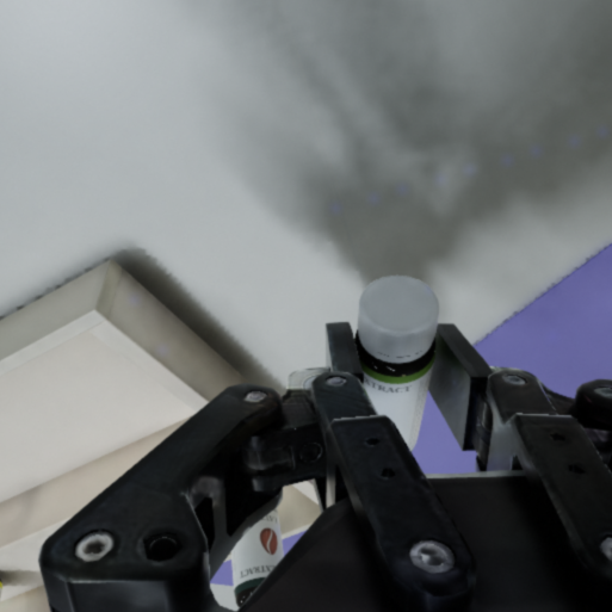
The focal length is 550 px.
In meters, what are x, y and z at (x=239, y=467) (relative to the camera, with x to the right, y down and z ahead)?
(-0.015, 0.036, 0.122)

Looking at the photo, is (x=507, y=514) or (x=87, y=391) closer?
(x=507, y=514)

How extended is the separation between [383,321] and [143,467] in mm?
70

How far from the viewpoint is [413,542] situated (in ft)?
0.238

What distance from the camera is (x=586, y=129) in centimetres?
17.8

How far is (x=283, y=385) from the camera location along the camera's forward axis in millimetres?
243

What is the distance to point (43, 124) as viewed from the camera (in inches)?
5.83

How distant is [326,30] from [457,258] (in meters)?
0.097

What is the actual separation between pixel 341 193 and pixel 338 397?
3.29 inches

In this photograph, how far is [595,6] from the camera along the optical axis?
0.498ft

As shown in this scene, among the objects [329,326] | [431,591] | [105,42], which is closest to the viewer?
[431,591]

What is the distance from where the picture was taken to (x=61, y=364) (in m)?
0.206

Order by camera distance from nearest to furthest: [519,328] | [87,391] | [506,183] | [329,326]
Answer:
[329,326] → [506,183] → [87,391] → [519,328]

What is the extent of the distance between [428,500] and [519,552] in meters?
0.015

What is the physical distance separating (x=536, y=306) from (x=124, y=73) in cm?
17.7

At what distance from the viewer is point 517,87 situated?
164mm

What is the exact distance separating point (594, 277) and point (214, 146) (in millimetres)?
160

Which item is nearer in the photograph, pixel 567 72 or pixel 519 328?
pixel 567 72

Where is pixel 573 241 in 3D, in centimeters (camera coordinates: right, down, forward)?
(10.1, -2.4, 21.2)

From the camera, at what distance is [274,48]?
14.5 centimetres

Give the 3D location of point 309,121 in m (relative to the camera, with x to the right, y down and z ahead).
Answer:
(0.001, -0.053, 0.160)

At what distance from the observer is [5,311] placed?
7.44 inches

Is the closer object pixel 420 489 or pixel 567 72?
pixel 420 489
